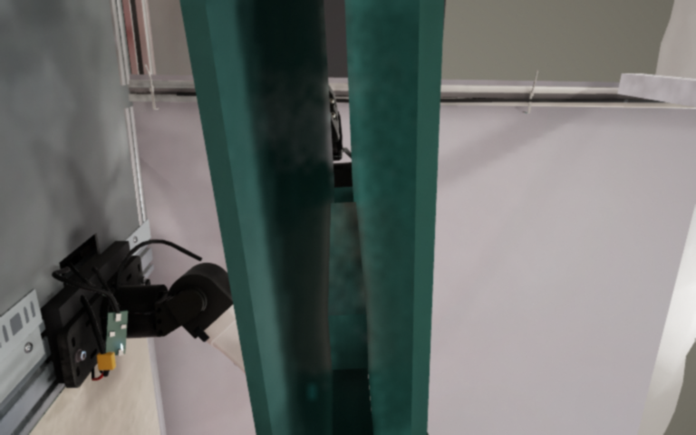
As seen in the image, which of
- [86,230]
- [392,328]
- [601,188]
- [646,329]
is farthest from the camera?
[646,329]

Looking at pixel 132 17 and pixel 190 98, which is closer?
pixel 190 98

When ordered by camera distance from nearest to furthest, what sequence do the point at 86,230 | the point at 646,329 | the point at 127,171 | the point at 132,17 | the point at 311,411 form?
the point at 311,411 < the point at 86,230 < the point at 127,171 < the point at 132,17 < the point at 646,329

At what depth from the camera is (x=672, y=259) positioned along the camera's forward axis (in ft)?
2.814

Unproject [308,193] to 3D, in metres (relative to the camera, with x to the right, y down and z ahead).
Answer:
(-0.009, -0.005, 0.108)

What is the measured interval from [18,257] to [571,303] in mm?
839

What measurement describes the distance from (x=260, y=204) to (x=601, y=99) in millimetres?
814

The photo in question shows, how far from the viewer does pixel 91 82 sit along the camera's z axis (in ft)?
1.905

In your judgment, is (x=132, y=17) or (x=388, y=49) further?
(x=132, y=17)

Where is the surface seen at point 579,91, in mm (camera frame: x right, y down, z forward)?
(355, -194, 733)

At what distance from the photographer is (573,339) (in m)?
0.896

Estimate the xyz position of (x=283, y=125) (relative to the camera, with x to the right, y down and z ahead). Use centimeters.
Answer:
(-0.9, -1.3, 6.8)

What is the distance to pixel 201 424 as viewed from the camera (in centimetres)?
90.1

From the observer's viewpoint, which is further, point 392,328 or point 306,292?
point 306,292

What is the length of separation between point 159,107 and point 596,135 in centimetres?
68.8

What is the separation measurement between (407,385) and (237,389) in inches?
35.75

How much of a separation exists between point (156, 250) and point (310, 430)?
2.505 feet

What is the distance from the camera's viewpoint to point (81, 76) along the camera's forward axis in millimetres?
557

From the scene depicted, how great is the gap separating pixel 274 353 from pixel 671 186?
0.947 meters

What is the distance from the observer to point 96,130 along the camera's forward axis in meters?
0.594

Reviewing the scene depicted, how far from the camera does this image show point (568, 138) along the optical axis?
0.774m

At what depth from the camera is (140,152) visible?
28.84 inches

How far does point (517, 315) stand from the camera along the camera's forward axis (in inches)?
34.29
